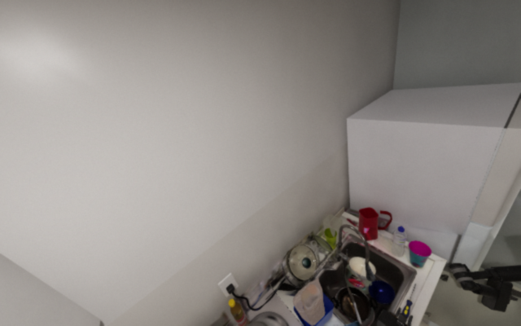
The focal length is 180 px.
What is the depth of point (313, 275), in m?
1.090
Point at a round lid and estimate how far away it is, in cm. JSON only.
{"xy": [304, 260], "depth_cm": 109.1}
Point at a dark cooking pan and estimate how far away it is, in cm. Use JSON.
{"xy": [361, 298], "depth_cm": 106.6}
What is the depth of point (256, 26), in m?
0.646
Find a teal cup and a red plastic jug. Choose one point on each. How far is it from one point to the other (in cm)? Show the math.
Teal cup: at (419, 257), depth ≈ 95.9 cm
Red plastic jug: at (369, 223), depth ≈ 114.2 cm
Gap across the image ≈ 20.2 cm
Depth gap = 114.2 - 95.9 = 18.3 cm
Distance = √(gap across the image² + depth gap²) = √(20.2² + 18.3²) = 27.3 cm
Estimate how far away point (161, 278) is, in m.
0.667
